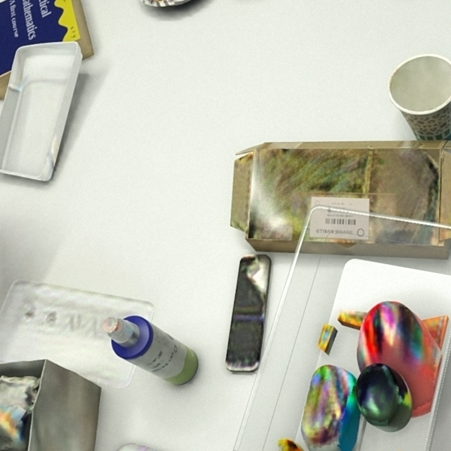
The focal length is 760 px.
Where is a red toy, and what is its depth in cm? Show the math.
Pixel: (387, 335)
Edges: (362, 321), (436, 386)
Size in the image = √((436 − 362)² + (386 − 321)²) = 98 px
Physical size ≈ 10.9 cm
Depth = focal length × physical size / size in the image = 760 × 10.9 / 98 = 84.5 cm
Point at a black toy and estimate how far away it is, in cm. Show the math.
Pixel: (377, 381)
Edges: (358, 406), (409, 389)
Size in the image = √((409 − 358)² + (406 − 389)²) = 54 px
Physical size ≈ 5.9 cm
Depth = focal length × physical size / size in the image = 760 × 5.9 / 54 = 83.0 cm
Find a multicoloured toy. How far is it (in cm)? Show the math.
Pixel: (332, 426)
Edges: (304, 409), (359, 420)
Size in the image = √((359 − 304)² + (420 − 409)²) = 56 px
Physical size ≈ 6.5 cm
Depth = focal length × physical size / size in the image = 760 × 6.5 / 56 = 88.2 cm
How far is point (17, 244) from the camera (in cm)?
116.3
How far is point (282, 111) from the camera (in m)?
1.130
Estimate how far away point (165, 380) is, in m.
0.958
